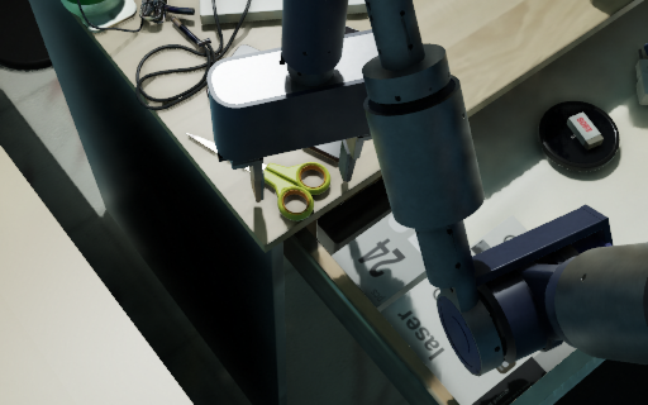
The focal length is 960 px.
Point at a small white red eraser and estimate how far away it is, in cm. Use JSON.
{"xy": [580, 127], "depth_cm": 104.0}
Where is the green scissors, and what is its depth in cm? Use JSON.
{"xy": [292, 181], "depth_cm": 91.4}
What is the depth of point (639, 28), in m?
1.140
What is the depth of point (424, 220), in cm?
70.3
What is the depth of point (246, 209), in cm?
90.7
